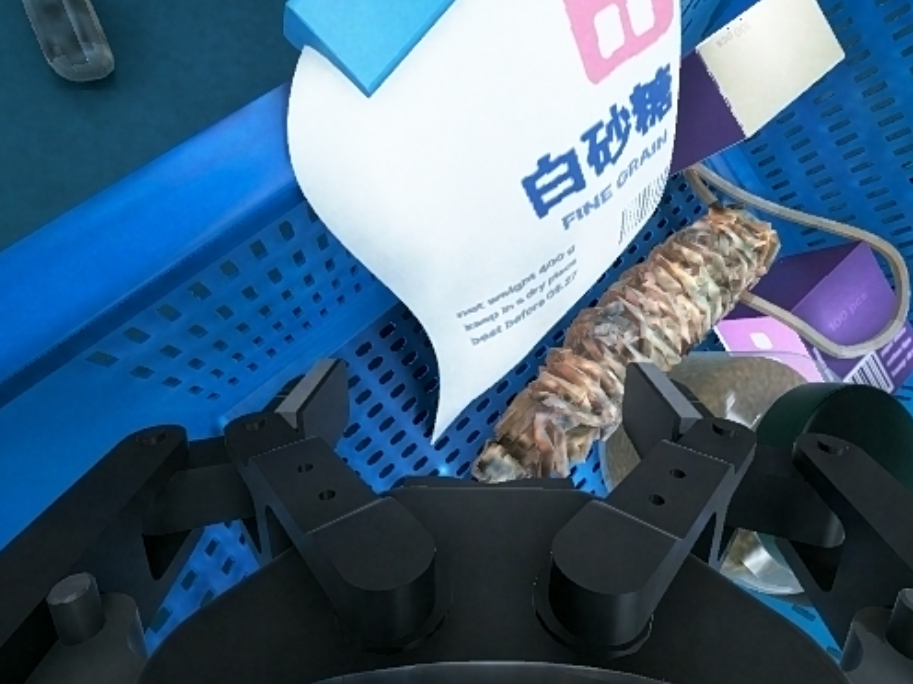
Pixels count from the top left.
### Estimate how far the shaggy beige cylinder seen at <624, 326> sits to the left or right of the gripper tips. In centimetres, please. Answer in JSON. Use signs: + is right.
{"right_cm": 5.6}

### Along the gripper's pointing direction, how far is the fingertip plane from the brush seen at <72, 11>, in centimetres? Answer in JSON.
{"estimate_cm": 4.1}

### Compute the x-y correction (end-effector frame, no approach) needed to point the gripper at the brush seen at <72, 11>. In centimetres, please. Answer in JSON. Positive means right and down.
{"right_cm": -13.8, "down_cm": -11.5}

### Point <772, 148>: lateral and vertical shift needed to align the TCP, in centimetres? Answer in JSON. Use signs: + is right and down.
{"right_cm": 14.4, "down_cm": -7.5}

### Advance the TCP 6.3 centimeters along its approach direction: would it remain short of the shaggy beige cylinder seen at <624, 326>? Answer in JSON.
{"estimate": false}

